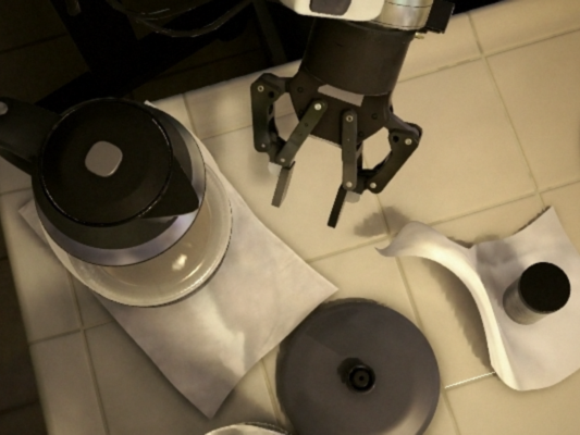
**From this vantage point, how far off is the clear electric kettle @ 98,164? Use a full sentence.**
The camera is separated from the clear electric kettle @ 98,164 by 63.8 cm.

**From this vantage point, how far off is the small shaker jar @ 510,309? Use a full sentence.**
The camera is separated from the small shaker jar @ 510,309 by 80.2 cm.

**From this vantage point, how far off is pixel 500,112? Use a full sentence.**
The camera is separated from pixel 500,112 by 88.3 cm.

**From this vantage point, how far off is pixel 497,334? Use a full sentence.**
The camera is separated from pixel 497,334 by 78.4 cm.

